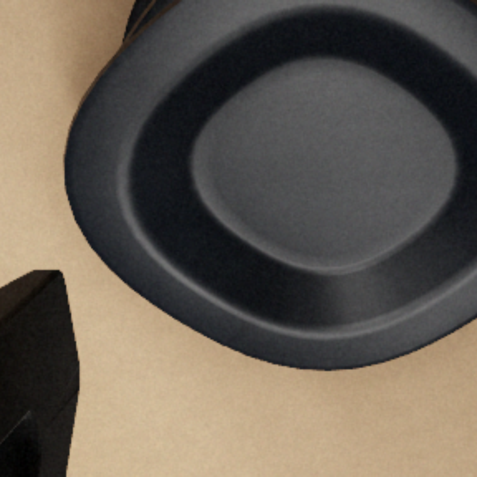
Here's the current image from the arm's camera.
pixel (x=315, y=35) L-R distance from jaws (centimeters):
left: 0.3
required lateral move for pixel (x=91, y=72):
left
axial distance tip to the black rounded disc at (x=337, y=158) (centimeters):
3.9
